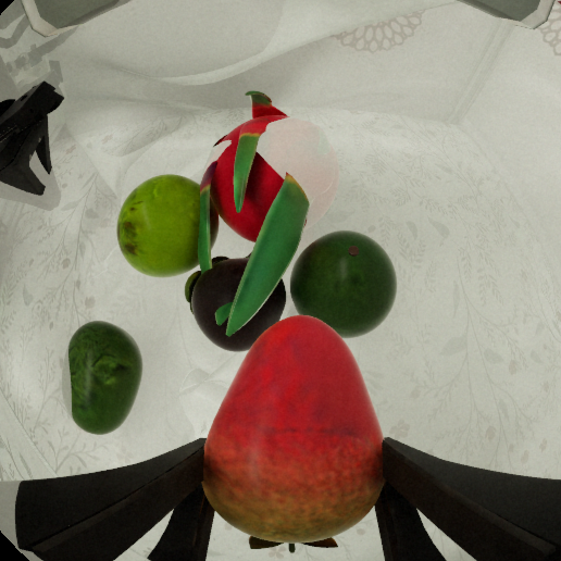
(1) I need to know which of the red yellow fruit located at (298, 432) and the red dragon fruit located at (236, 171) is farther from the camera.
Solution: the red dragon fruit
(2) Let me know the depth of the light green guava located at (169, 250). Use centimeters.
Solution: approx. 16.1 cm
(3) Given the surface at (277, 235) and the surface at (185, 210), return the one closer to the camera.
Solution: the surface at (277, 235)
